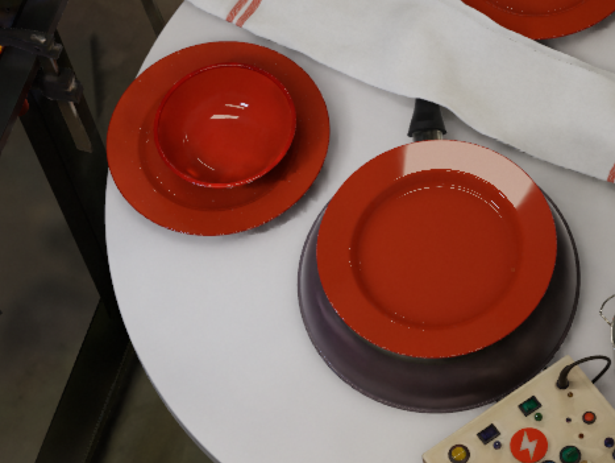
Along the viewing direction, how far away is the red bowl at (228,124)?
291 cm
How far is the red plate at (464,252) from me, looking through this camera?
273 cm
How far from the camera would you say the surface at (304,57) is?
295 cm
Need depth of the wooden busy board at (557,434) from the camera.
266 cm
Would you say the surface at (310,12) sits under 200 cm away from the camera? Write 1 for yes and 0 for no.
0
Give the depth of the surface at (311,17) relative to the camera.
296 cm
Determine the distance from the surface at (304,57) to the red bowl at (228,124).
13 cm
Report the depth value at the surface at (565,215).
282 cm
